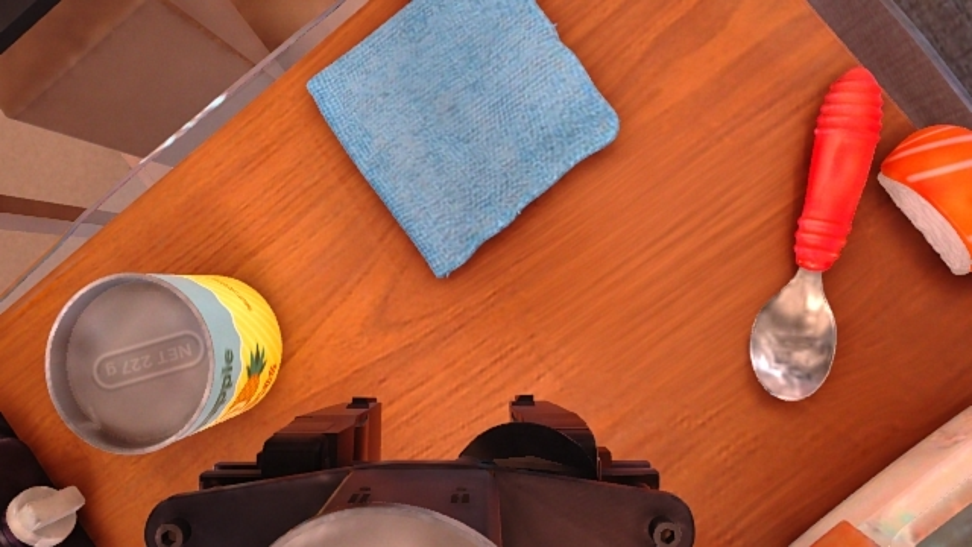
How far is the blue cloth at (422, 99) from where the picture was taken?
~253 millimeters
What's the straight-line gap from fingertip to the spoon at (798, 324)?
~157 millimeters
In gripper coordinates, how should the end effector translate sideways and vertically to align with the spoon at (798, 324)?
right 139 millimeters, up 31 millimeters
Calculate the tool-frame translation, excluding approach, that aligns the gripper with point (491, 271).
right 14 millimeters, up 53 millimeters
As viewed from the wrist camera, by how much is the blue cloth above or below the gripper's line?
up 126 millimeters
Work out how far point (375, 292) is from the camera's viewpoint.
~263 millimeters
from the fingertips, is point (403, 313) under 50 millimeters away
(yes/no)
no
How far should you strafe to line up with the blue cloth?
left 15 millimeters
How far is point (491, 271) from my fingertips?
~98 millimeters
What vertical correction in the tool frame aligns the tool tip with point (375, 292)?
up 44 millimeters
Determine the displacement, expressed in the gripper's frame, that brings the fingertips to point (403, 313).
left 24 millimeters, up 35 millimeters, forward 85 millimeters
